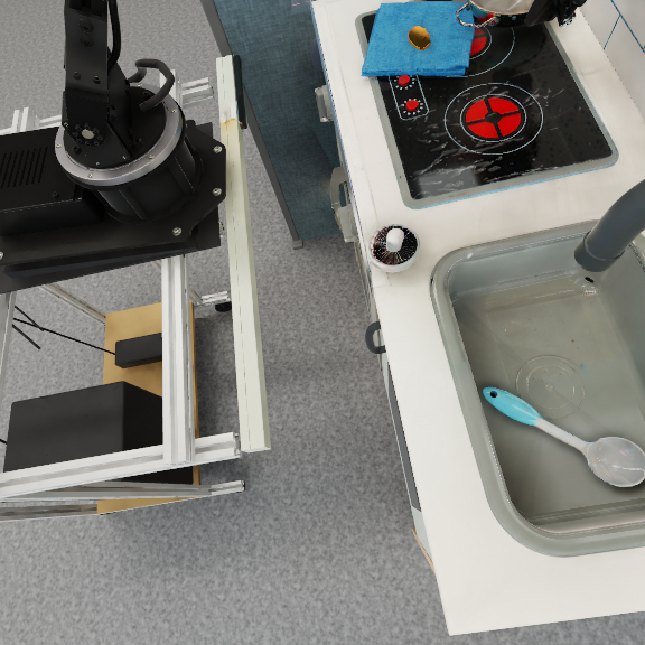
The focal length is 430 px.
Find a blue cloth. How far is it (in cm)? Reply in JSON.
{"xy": [446, 39], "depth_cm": 46.5}
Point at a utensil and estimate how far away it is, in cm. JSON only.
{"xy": [629, 463], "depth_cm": 35.3}
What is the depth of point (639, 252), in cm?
35.6
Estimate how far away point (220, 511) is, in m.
0.952
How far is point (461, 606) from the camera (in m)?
0.292
